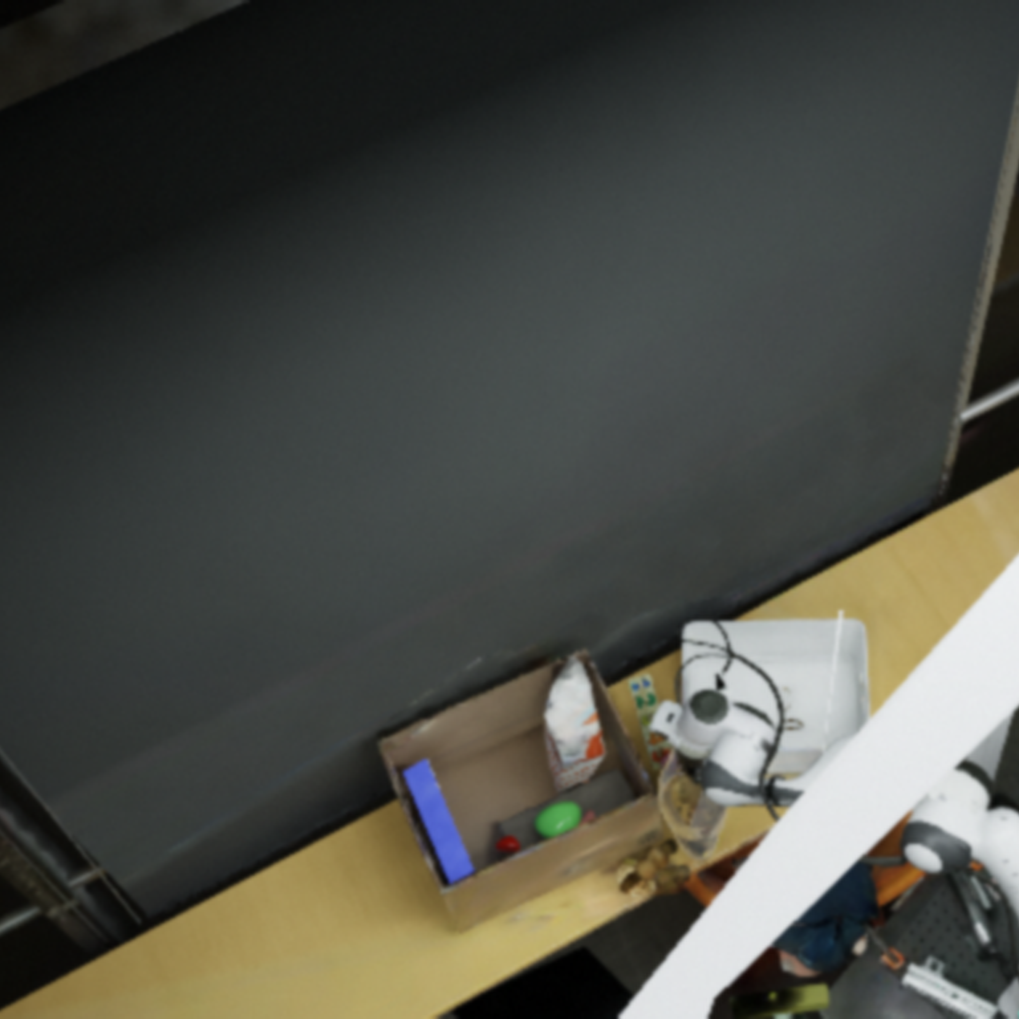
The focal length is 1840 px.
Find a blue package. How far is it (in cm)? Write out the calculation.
Pixel: (455, 866)
Edges: (414, 764), (462, 878)
Span in the image = √((462 - 414)² + (878 - 764)²) = 124 px
Physical span ≈ 25.2 cm
Depth = focal length · physical span / span in the image = 1840 · 25.2 / 124 = 373.9 cm
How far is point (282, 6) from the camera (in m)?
2.099
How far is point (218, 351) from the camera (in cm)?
252.6
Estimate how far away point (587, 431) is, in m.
3.192
